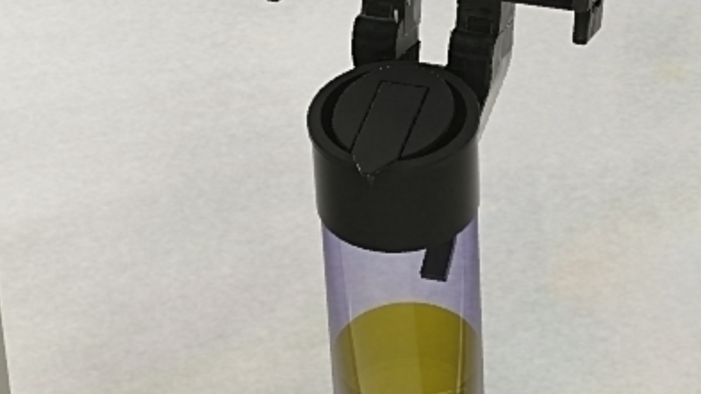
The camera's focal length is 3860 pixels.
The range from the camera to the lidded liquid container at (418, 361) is 1.70 metres.
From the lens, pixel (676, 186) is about 1.96 metres away.
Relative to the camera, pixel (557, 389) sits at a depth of 1.85 metres.
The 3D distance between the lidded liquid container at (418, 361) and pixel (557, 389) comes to 0.16 metres.
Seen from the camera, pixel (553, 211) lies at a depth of 1.95 metres.
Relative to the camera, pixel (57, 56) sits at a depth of 2.07 metres.
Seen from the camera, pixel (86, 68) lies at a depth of 2.06 metres.
